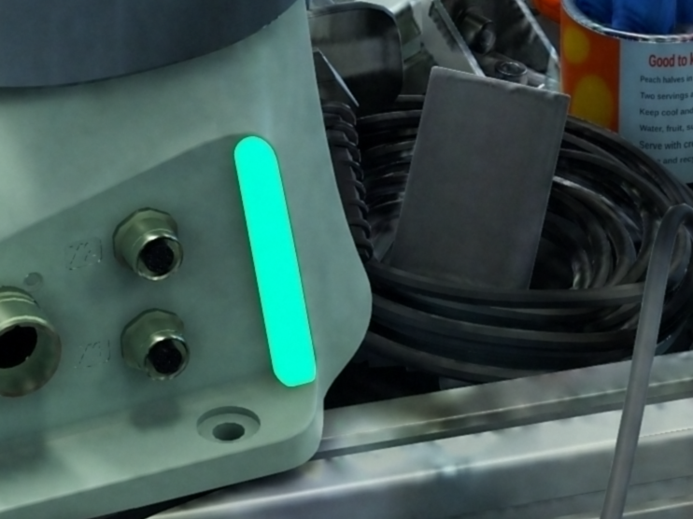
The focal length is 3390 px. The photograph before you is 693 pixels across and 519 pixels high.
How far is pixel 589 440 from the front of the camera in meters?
0.899

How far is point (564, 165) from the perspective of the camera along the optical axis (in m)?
1.041

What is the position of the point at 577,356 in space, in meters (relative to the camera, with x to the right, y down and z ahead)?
(0.066, 0.028, 0.972)

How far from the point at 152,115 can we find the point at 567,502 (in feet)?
0.533

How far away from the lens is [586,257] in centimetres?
102.1

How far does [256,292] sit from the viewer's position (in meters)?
0.884

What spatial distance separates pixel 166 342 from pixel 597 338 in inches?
6.06

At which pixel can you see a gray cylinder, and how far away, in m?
(498, 207), 1.000 m

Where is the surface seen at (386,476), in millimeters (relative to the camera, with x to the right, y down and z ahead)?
(10, 57, 887)

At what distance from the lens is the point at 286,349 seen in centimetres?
89.2

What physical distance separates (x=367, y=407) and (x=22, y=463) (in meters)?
0.100

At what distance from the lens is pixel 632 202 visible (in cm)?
104.7

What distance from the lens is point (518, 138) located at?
0.999 meters

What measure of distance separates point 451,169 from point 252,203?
0.145 m

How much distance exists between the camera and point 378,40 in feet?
3.351
